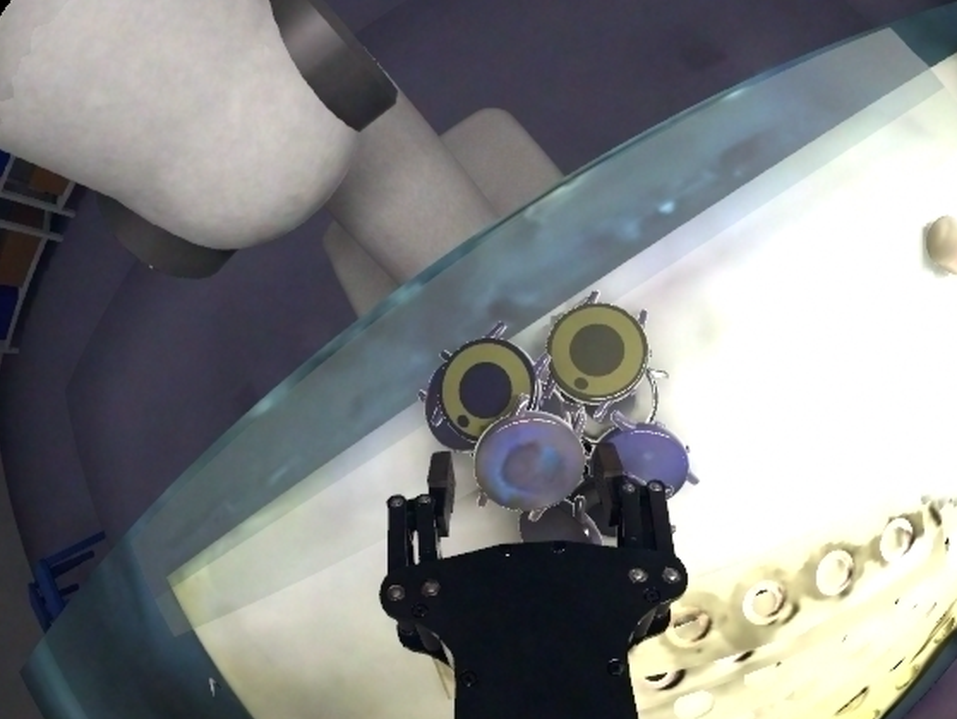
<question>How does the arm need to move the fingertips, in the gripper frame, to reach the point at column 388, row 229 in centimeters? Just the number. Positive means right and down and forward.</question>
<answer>-13.7, -4.2, +35.9</answer>
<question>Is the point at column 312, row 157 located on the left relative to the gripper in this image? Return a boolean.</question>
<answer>True</answer>
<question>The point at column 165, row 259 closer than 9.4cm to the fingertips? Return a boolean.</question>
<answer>False</answer>
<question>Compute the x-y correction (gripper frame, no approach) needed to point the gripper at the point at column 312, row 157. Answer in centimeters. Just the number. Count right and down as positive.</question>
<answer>-9.2, -12.6</answer>
